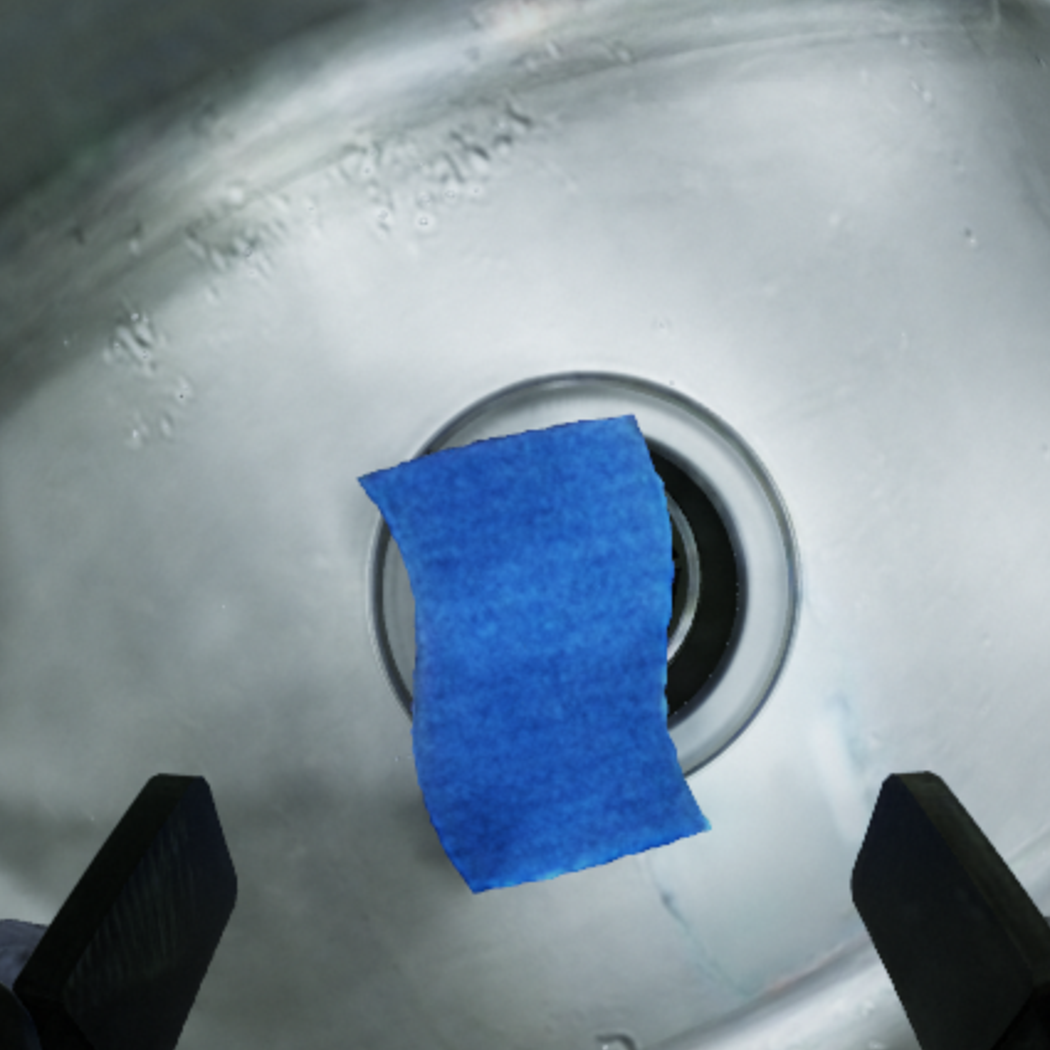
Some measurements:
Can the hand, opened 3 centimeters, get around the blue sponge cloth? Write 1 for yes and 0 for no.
0
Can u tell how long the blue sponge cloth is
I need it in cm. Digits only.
11.1
